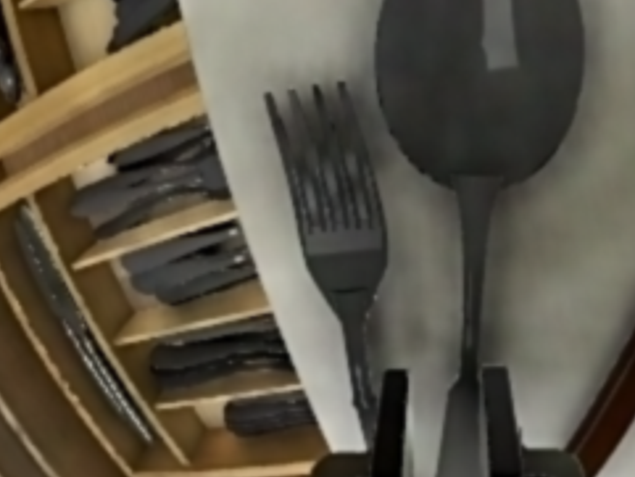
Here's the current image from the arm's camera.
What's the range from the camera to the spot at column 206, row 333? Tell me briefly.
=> The depth of the spot at column 206, row 333 is 38.5 centimeters.
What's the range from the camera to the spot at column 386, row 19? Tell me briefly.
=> The depth of the spot at column 386, row 19 is 9.8 centimeters.
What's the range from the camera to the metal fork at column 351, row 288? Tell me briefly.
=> The depth of the metal fork at column 351, row 288 is 13.0 centimeters.
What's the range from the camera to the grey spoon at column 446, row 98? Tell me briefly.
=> The depth of the grey spoon at column 446, row 98 is 10.7 centimeters.
